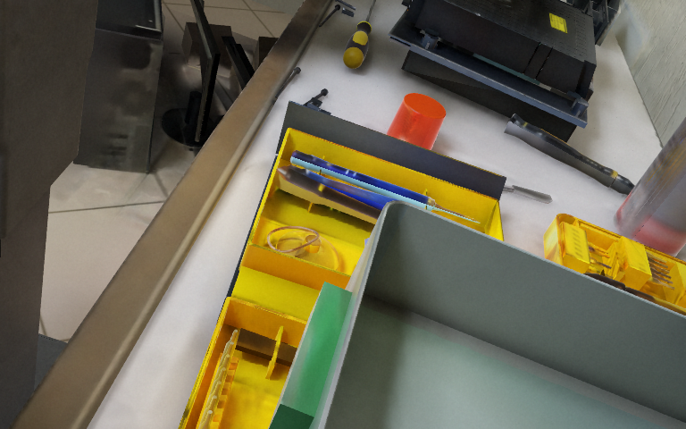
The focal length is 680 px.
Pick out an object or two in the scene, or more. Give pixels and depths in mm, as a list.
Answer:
- blue precision screwdriver (430, 205): 426 mm

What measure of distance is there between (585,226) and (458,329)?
0.731 ft

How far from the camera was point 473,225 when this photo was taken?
1.483 ft

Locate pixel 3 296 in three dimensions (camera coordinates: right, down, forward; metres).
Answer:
(-0.366, 0.088, 0.735)

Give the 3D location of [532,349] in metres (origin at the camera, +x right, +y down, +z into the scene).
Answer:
(0.078, 0.055, 0.279)

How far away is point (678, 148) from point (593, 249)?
9.5 cm

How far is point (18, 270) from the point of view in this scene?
75.3 cm

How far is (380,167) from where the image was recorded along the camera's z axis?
0.441 meters

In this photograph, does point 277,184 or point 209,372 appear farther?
point 277,184

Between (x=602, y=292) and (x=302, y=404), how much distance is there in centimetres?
13.0

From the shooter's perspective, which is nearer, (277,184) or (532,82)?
(277,184)

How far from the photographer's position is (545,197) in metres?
0.516

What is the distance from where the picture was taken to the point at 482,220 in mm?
452

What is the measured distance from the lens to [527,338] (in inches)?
10.89

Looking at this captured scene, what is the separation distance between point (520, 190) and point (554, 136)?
0.300 ft

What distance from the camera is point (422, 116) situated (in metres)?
0.484

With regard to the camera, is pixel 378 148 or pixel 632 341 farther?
pixel 378 148

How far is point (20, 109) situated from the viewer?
0.575 metres
